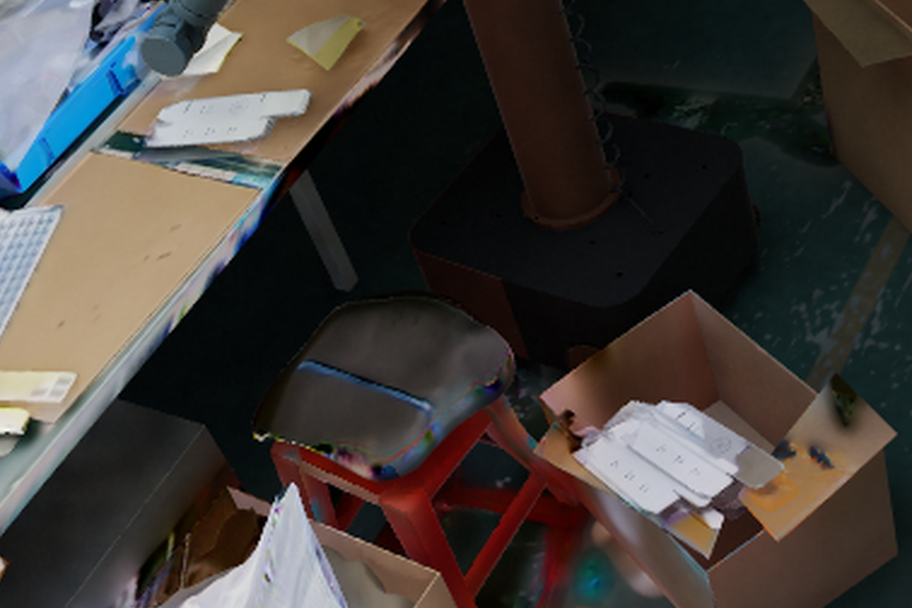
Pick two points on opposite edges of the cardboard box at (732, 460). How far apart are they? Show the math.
Actual size: about 55.8 cm
Edge pixels: (620, 335), (847, 588)
Size in pixels = sqrt((847 - 620)^2 + (588 - 335)^2) = 340 px
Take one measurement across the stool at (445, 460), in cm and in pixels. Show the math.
Actual size: about 47.0 cm
Edge pixels: (306, 344), (521, 524)
Size in pixels = sqrt((521 - 306)^2 + (524 - 344)^2) = 280 px
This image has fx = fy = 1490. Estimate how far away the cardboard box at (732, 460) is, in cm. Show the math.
Distance = focal length * actual size / size in pixels = 1490 * 55.8 / 340 = 244.5 cm
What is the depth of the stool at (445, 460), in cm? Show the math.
Distance = focal length * actual size / size in pixels = 1490 * 47.0 / 280 = 250.1 cm
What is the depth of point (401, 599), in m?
2.287
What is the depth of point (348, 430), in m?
2.279
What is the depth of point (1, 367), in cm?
223.6
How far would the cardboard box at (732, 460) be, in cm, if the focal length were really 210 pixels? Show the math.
Distance = focal length * actual size / size in pixels = 210 * 55.8 / 340 = 34.5 cm
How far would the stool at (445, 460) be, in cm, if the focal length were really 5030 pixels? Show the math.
Distance = focal length * actual size / size in pixels = 5030 * 47.0 / 280 = 844.3 cm
